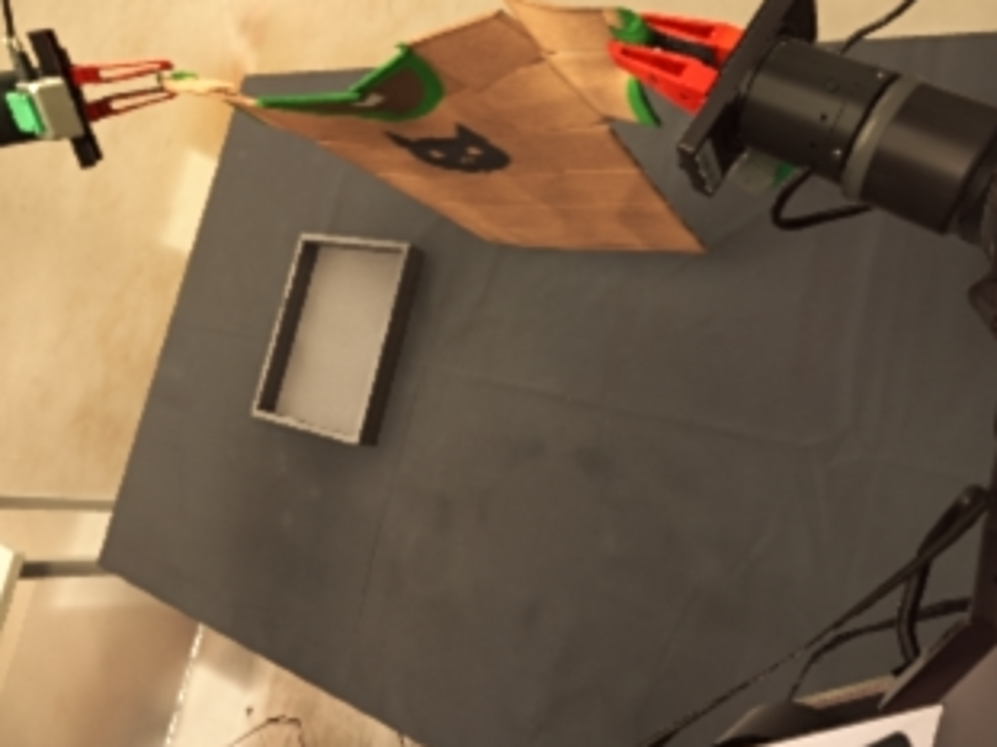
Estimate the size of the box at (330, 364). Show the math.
Physical size: about 28.6 cm
Opposite edges: (313, 432), (362, 241)
Apparent size = sqrt((362 - 313)^2 + (432 - 241)^2) = 197 px
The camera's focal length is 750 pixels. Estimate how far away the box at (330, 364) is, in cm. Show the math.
Distance = focal length * physical size / apparent size = 750 * 28.6 / 197 = 108.9 cm
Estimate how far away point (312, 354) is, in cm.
112.2
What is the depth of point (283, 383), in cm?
113.9
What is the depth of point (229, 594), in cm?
110.4
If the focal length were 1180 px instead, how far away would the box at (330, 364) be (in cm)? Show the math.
Distance = focal length * physical size / apparent size = 1180 * 28.6 / 197 = 171.3 cm
